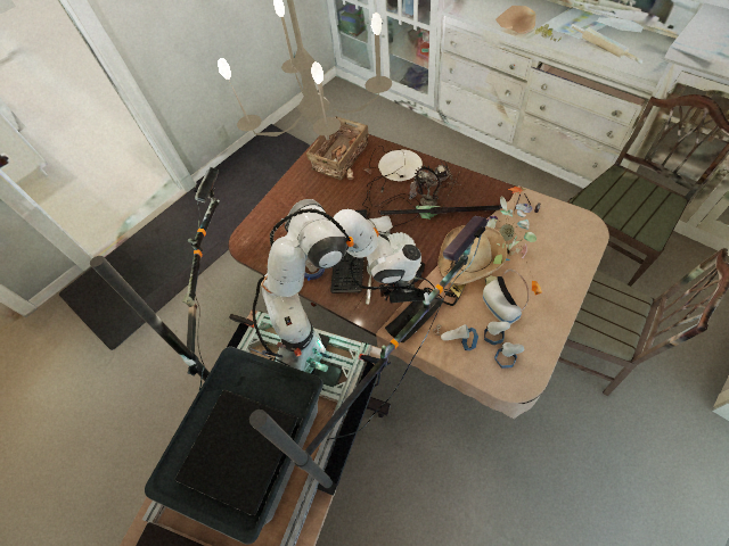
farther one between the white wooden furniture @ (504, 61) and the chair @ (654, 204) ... The white wooden furniture
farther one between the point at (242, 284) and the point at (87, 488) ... The point at (242, 284)
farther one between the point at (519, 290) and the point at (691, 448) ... The point at (691, 448)
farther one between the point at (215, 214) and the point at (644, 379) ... The point at (215, 214)
